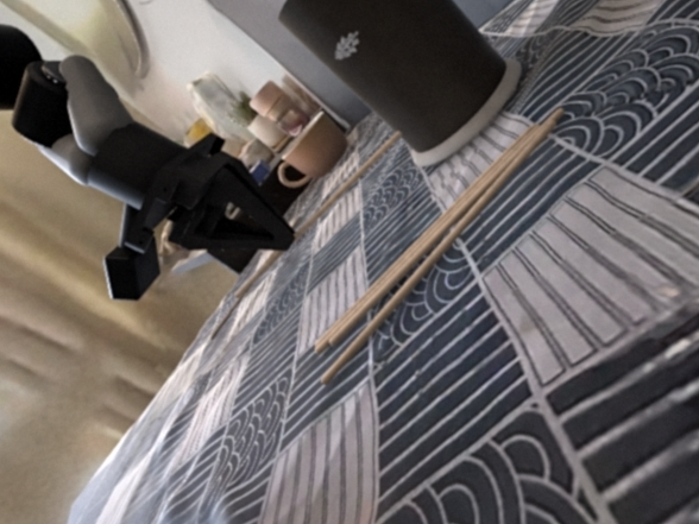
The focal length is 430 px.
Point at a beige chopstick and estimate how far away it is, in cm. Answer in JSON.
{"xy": [334, 196], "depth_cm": 33.6}
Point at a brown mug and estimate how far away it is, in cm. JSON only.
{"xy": [320, 149], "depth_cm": 67.8}
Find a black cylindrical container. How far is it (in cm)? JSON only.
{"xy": [402, 12], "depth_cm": 29.8}
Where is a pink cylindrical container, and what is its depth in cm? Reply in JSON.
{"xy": [278, 101], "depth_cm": 80.8}
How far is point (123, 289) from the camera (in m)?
0.340
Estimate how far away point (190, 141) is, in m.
1.080
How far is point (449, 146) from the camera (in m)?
0.334
